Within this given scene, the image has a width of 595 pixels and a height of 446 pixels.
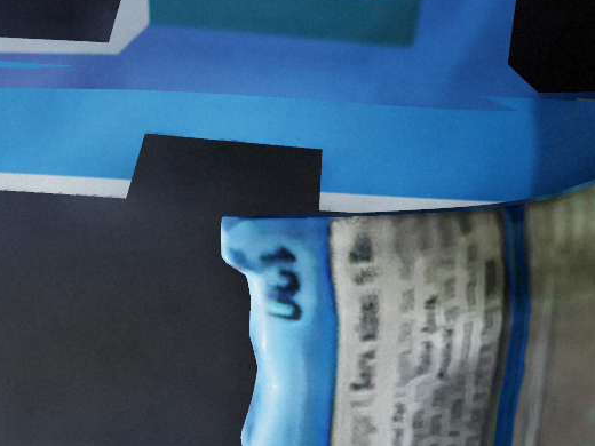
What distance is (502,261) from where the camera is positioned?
0.138m

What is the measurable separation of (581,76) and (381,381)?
0.045 metres

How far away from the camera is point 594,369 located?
144mm

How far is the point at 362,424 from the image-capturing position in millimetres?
142

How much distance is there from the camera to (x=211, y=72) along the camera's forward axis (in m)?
0.141

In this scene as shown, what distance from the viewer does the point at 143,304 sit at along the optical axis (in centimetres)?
15.8

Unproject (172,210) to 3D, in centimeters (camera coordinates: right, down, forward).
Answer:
(-1.5, -0.1, 15.0)

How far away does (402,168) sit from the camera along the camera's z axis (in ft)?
0.505

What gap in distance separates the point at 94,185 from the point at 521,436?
58 millimetres

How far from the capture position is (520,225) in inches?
5.46

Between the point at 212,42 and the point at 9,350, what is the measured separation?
0.050 m

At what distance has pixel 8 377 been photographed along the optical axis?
0.527 ft

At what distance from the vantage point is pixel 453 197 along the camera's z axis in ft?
0.518

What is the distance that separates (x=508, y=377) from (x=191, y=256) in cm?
4.2

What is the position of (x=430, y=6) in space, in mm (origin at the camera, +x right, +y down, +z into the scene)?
(15, -24, 143)

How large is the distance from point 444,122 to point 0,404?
6.9cm

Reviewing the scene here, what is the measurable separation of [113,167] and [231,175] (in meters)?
0.014

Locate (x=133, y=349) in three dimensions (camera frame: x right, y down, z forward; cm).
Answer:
(-2.2, 1.7, 16.2)
